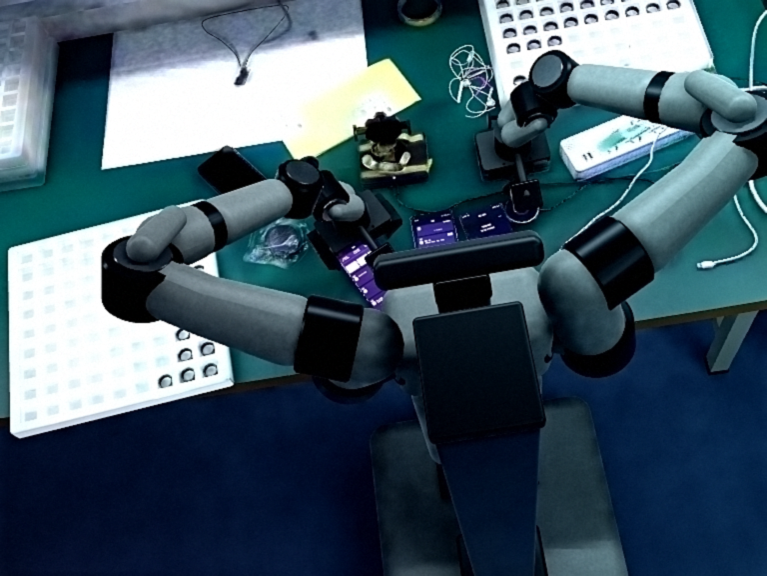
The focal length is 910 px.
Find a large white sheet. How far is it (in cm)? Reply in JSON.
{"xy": [151, 113], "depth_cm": 169.8}
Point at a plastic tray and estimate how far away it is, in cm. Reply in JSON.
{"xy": [36, 119], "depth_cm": 167.6}
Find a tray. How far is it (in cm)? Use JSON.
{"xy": [16, 181], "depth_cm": 163.9}
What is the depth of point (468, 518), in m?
1.141
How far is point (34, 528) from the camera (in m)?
2.156
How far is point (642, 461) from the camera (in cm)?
202.8
